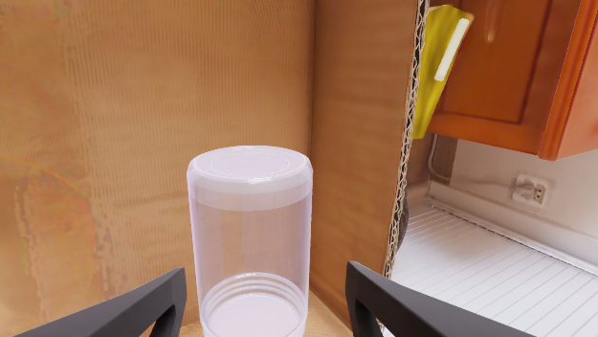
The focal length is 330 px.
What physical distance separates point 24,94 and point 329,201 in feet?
0.465

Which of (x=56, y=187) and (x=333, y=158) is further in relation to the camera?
(x=333, y=158)

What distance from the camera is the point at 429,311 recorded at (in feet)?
0.243

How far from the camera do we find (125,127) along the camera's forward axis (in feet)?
0.429

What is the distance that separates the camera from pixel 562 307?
73.5 centimetres

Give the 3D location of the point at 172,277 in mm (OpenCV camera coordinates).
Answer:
(-43, 37, 108)

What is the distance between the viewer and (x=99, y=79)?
0.398 ft

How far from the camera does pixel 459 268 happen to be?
851mm

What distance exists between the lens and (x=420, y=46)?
12.8cm

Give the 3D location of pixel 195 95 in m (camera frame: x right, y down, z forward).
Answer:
(-0.046, -0.033, 0.143)

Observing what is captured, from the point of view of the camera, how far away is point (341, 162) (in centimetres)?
16.8

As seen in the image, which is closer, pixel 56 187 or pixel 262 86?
pixel 56 187

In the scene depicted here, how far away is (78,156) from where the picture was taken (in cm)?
12.4

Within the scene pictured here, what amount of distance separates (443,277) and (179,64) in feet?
2.754

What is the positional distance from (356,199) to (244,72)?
8.2cm

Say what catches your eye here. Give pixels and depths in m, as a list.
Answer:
- clear plastic jar [259,182]: 0.115 m

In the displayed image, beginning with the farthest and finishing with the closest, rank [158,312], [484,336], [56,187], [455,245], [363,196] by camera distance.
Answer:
[455,245], [363,196], [56,187], [158,312], [484,336]

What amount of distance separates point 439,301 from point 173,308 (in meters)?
0.085
